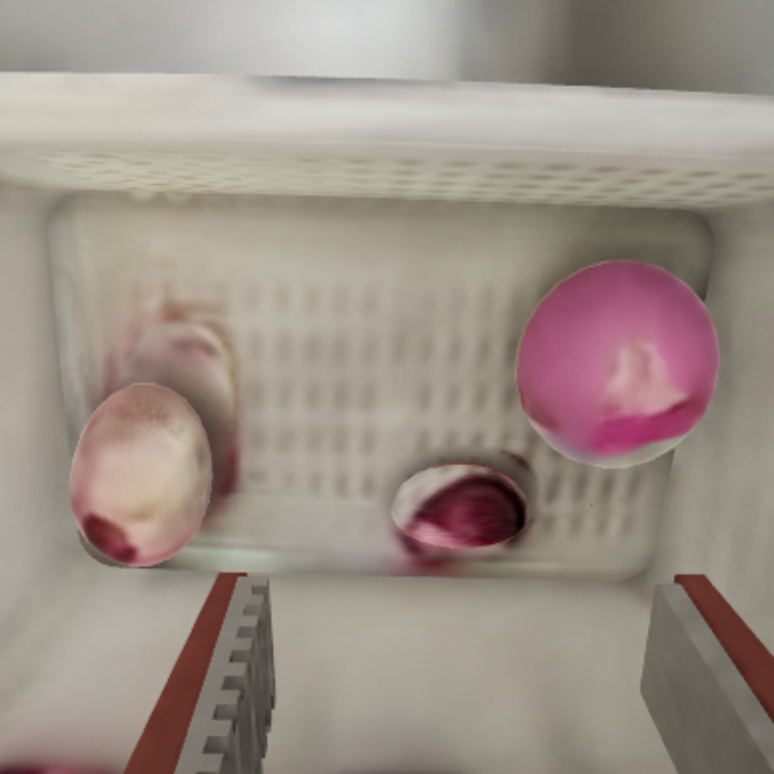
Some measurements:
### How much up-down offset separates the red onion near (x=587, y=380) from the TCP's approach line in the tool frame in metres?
0.013 meters up

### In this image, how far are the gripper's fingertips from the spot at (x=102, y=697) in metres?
0.121 meters

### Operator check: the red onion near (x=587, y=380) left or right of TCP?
right

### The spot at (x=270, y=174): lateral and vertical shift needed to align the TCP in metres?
0.034 meters to the left / 0.056 meters up

